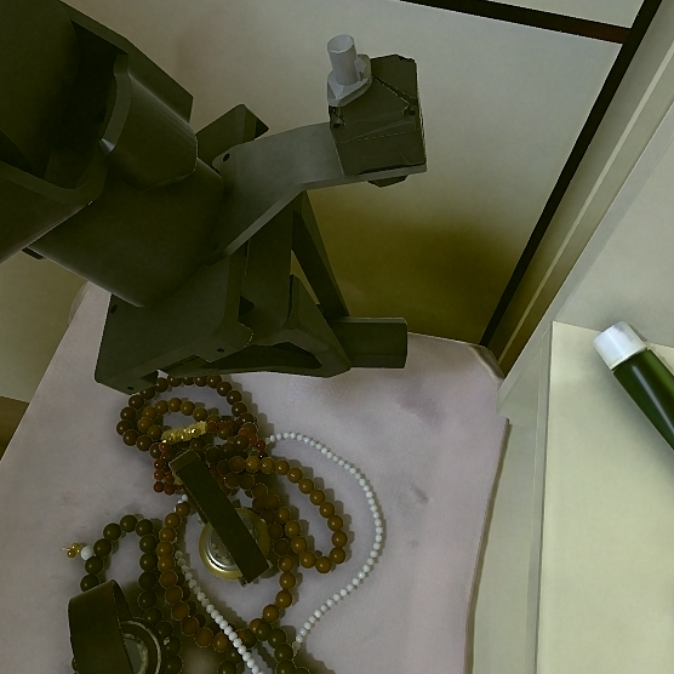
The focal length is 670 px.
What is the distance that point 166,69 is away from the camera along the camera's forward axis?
49.1 centimetres

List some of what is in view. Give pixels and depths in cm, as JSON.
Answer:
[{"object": "dark bead necklace", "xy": [131, 521], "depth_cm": 31.3}, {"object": "dark green squeeze tube", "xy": [644, 367], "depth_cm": 25.5}, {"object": "brown bead necklace", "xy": [270, 506], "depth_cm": 32.0}, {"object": "dark brown bead bracelet", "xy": [244, 416], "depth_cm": 34.0}, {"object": "dark watch", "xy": [106, 628], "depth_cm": 25.3}]

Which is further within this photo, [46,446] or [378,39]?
[378,39]

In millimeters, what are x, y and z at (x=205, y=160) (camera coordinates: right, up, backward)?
(-50, 67, -251)

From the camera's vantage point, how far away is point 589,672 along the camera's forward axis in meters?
0.213

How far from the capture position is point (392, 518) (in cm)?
32.8

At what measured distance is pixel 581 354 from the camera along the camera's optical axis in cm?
27.7

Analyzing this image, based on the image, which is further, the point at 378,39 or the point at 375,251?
the point at 375,251

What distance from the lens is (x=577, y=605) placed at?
0.734 feet

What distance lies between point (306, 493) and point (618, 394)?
5.91 inches

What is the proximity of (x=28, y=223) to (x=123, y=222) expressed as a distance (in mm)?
29

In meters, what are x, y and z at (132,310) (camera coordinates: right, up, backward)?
(-0.073, 0.009, -0.238)

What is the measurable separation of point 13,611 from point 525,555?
239 mm

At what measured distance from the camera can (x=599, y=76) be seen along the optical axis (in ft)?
1.386

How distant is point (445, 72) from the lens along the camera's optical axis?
443 millimetres

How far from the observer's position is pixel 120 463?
33.5cm

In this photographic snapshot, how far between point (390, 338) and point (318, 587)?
4.71 inches

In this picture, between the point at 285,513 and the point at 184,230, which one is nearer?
the point at 184,230
